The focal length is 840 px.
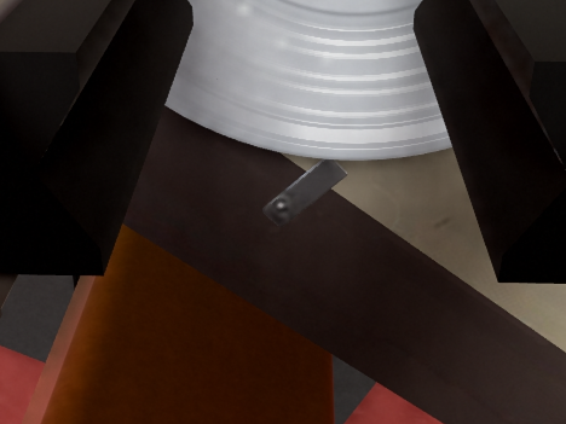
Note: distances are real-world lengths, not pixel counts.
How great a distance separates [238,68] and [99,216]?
98 millimetres

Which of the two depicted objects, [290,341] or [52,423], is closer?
[52,423]

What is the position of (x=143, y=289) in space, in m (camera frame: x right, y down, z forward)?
(-0.080, 0.045, 0.488)

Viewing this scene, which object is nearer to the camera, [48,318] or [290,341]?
[290,341]

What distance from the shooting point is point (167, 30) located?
4.44 inches

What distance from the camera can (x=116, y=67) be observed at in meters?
0.09

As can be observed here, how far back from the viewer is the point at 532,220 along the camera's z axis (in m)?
0.07

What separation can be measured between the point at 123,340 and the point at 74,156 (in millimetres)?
386

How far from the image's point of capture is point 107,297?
472 mm

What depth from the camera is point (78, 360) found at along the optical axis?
1.405 ft

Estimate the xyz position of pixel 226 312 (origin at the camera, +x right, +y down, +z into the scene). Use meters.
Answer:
(-0.034, 0.060, 0.509)

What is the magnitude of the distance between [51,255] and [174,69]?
1.81 inches

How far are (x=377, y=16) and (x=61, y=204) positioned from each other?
0.365ft

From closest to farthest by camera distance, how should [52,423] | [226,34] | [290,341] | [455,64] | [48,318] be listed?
[455,64], [226,34], [52,423], [290,341], [48,318]

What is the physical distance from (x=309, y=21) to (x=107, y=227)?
0.341ft

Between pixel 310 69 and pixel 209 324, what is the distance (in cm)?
34.1

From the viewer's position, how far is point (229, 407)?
0.45 meters

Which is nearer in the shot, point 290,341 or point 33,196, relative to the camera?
point 33,196

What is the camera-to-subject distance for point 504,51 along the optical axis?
0.232ft

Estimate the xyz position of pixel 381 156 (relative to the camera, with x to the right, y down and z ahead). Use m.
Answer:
(0.020, -0.011, 0.169)

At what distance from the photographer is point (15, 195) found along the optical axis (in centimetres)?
6.8

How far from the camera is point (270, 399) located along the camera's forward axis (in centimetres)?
46.7

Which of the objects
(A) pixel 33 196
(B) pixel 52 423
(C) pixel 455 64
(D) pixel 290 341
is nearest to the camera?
(A) pixel 33 196
